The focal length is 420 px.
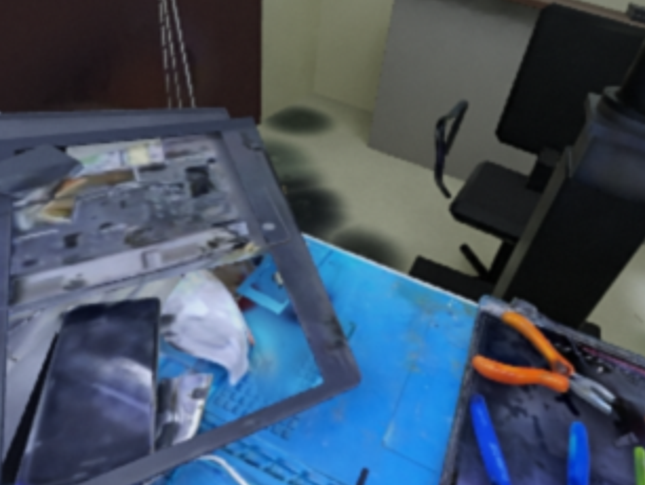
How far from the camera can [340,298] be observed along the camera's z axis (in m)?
0.426

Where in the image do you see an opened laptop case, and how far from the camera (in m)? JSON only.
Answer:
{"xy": [91, 211], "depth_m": 0.414}

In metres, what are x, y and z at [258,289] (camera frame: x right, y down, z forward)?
(-0.053, 0.047, 0.428)

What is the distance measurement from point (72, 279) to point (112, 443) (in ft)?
0.439

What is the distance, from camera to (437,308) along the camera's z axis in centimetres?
42.3

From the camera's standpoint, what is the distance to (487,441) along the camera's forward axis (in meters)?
0.297

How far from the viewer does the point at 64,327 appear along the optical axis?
0.347 metres

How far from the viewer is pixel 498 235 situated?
3.680ft

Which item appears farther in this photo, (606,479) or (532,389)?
(532,389)

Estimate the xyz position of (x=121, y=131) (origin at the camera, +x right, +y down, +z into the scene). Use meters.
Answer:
(-0.201, -0.118, 0.487)

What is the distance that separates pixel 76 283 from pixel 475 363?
325 millimetres

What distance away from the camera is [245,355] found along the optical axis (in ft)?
1.153

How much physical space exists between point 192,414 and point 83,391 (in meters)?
0.070

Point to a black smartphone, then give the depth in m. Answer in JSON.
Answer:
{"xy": [81, 412], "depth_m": 0.296}

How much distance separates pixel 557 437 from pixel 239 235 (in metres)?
0.317

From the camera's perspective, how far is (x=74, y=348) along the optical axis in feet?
1.093

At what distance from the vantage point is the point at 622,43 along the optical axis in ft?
3.399

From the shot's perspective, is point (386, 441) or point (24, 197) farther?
point (24, 197)

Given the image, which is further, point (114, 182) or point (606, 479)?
point (114, 182)
